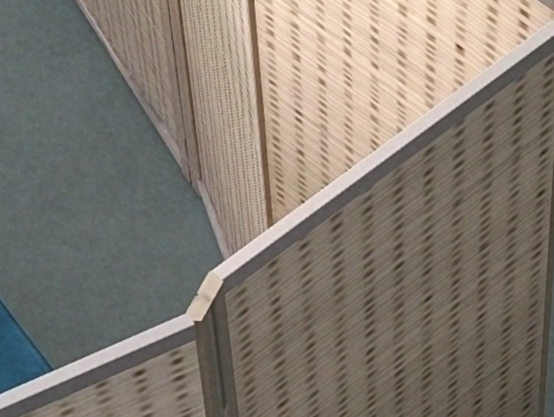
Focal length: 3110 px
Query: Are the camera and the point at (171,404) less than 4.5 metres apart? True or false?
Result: True.
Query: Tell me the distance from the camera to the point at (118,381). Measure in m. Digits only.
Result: 3.13
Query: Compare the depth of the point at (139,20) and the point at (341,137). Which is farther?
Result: point at (139,20)
